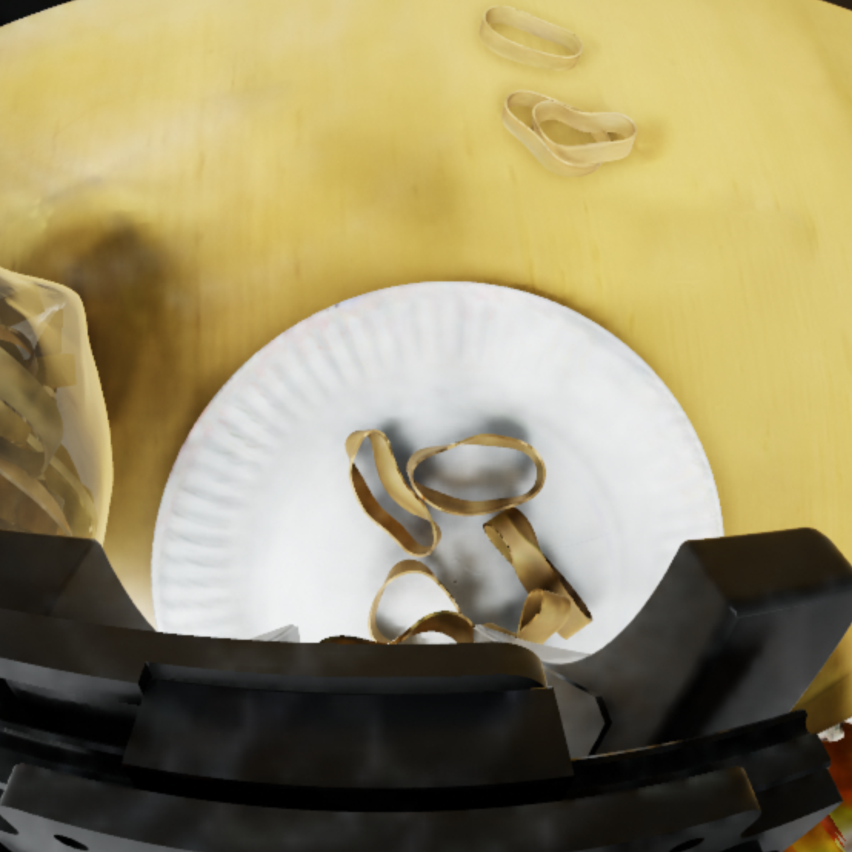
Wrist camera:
Must the end effector translate rightward to align with the oval rubber band near (443, 499)?
A: Yes
B: No
A

Does the TCP fall short of the oval rubber band near (443, 499) after 4 centimetres along its heading?
A: Yes
B: No
A

